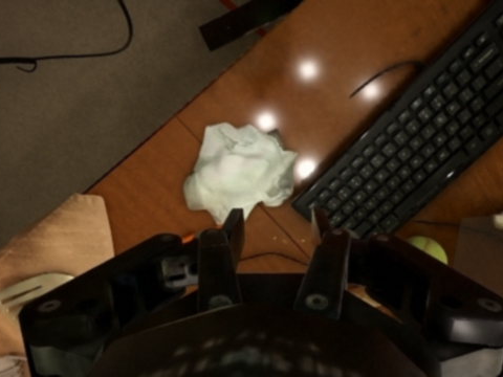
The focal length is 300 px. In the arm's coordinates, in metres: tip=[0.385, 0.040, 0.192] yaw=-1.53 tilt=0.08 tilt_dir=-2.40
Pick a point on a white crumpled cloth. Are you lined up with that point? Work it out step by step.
White crumpled cloth: pixel (252, 169)
Spot straight below the gripper: (274, 154)
Gap right in the image ≈ -0.029 m
Gap up in the image ≈ -0.018 m
Image right, in the arm's axes = (cos(yaw), sin(yaw)) = (cos(-1.53), sin(-1.53)) = (0.041, -0.999)
Image up, in the arm's axes = (-sin(yaw), cos(yaw)) = (0.999, 0.041)
Move = gap right × image right + gap up × image up = -0.029 × (0.041, -0.999) + (-0.018) × (0.999, 0.041) = (-0.019, 0.028) m
New position = tip + move = (0.385, 0.040) + (-0.019, 0.028) = (0.366, 0.068) m
Length of the move = √((-0.019)² + 0.028²) = 0.034 m
Lined up (within 0.02 m)? 0.034 ≥ 0.02, so no
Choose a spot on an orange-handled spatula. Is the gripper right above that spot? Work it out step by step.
Orange-handled spatula: pixel (46, 284)
Spot straight below the gripper: (274, 154)
Gap right in the image ≈ -0.310 m
Gap up in the image ≈ -0.173 m
Image right, in the arm's axes = (cos(yaw), sin(yaw)) = (cos(-1.53), sin(-1.53)) = (0.041, -0.999)
Image up, in the arm's axes = (-sin(yaw), cos(yaw)) = (0.999, 0.041)
Move = gap right × image right + gap up × image up = -0.310 × (0.041, -0.999) + (-0.173) × (0.999, 0.041) = (-0.186, 0.303) m
New position = tip + move = (0.385, 0.040) + (-0.186, 0.303) = (0.199, 0.343) m
Length of the move = √((-0.186)² + 0.303²) = 0.356 m
Lined up (within 0.02 m)? 0.356 ≥ 0.02, so no
